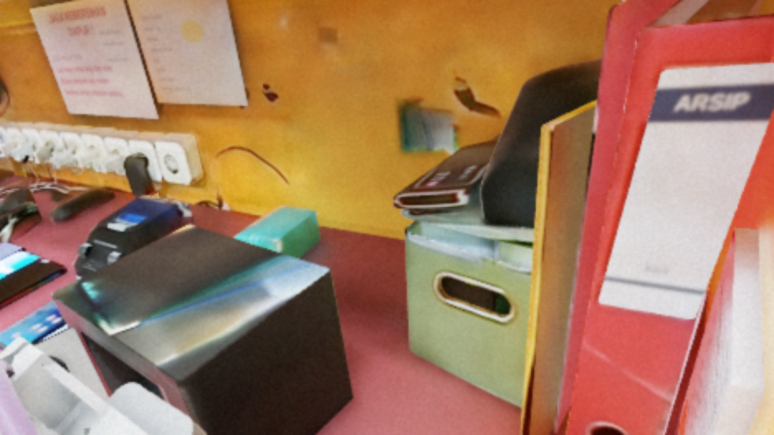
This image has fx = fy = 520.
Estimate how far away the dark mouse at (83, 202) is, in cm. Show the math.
True size ≈ 14.3 cm
Edges: (51, 219), (110, 190)
Apparent size = √((110 − 51)² + (219 − 190)²) = 66 px
Distance from the camera = focal length × true size ÷ apparent size = 520 × 14.3 ÷ 66 = 112.7 cm
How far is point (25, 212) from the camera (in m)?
1.074
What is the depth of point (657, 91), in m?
0.279
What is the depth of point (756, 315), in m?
0.270
